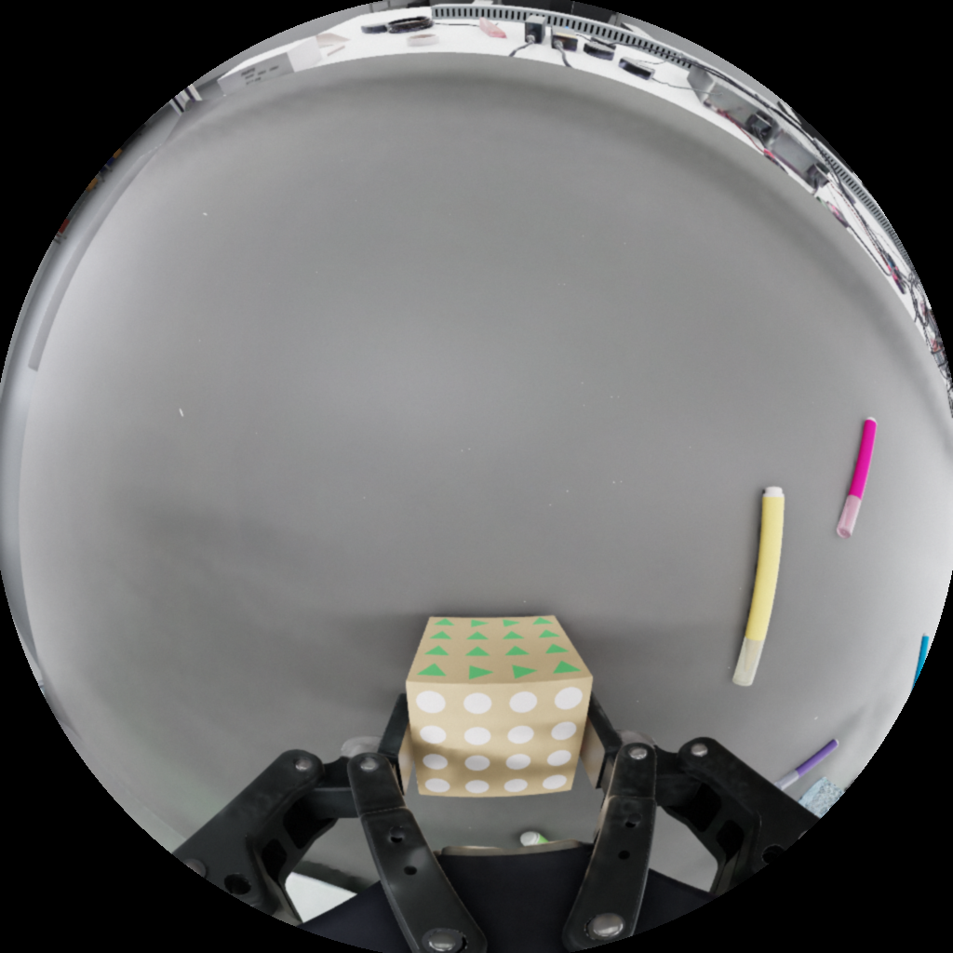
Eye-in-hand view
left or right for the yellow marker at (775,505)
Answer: right
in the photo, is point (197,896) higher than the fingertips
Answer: no
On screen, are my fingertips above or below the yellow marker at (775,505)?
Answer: below
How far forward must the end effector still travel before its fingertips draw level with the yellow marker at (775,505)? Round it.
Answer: 3 centimetres
